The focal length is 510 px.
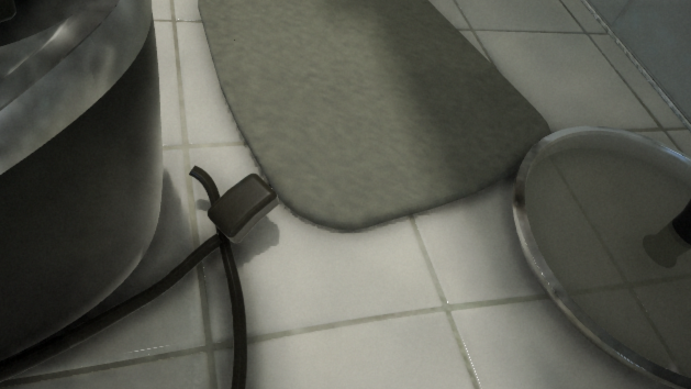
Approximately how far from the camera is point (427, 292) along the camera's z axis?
249 mm

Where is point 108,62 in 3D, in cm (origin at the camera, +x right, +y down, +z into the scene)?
(-5.8, -3.2, 12.5)

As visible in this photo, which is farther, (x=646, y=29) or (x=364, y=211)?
(x=646, y=29)

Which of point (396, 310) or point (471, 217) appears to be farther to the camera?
point (471, 217)

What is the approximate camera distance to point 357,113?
0.992ft

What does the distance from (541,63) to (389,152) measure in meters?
0.178

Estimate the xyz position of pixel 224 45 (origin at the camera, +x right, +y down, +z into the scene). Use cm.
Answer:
(-7.4, -9.1, 31.5)

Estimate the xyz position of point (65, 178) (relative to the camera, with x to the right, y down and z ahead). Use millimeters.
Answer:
(-74, -4, 135)

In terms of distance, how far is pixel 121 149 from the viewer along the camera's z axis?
149 millimetres

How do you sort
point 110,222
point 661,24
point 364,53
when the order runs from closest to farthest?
1. point 110,222
2. point 364,53
3. point 661,24

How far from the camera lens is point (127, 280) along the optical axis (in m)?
0.221

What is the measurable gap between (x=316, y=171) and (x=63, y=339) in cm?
13.6

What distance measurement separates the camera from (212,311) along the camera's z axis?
8.71 inches

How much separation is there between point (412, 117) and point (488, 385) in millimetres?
157

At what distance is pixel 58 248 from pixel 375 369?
13.3 centimetres

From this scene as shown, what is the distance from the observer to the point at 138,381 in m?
0.198

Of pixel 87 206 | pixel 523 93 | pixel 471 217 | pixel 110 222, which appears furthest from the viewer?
pixel 523 93

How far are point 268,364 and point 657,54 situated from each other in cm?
38.2

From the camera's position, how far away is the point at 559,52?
0.406 m

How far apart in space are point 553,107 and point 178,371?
0.295 m

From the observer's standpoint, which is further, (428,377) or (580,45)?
(580,45)

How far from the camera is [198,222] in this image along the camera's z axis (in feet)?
0.809

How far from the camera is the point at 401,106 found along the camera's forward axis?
1.033 feet
